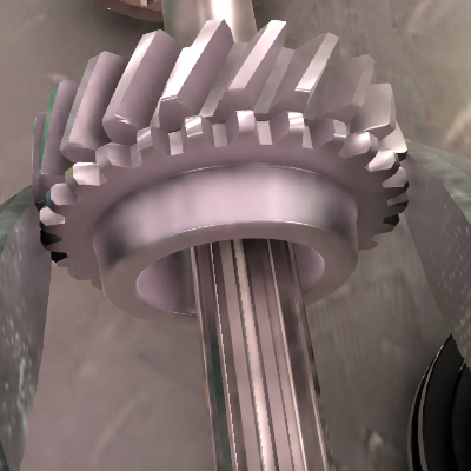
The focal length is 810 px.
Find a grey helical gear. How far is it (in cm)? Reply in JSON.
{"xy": [337, 184], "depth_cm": 11.7}
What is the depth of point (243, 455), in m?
0.104
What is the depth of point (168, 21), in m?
0.153
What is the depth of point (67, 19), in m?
0.224
